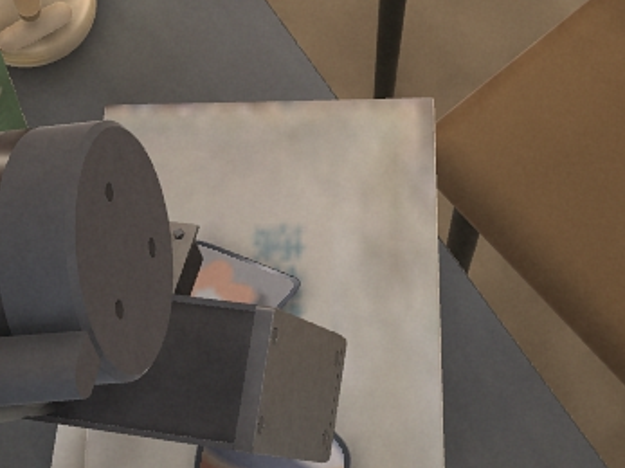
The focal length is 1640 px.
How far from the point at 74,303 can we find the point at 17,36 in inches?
21.03

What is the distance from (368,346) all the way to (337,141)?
0.330ft

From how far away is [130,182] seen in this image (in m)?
0.355

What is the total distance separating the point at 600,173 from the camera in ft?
3.710

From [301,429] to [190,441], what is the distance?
0.163 ft

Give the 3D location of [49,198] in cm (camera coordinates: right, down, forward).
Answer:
(-5.2, -0.7, 32.7)

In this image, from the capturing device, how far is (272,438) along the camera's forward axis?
19.70 inches

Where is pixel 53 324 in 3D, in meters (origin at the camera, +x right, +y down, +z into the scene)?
(-0.052, 0.018, 0.328)

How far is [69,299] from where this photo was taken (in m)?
0.325

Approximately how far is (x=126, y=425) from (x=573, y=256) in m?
0.657

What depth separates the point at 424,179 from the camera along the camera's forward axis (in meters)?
0.751

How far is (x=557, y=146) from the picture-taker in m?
1.138

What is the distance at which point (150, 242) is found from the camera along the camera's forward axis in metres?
0.363

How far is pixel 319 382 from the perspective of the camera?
54.0 centimetres

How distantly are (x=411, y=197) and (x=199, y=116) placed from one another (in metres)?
0.107

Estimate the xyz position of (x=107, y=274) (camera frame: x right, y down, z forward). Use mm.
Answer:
(-42, 8, 338)

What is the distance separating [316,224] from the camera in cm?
74.1

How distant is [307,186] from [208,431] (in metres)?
0.273
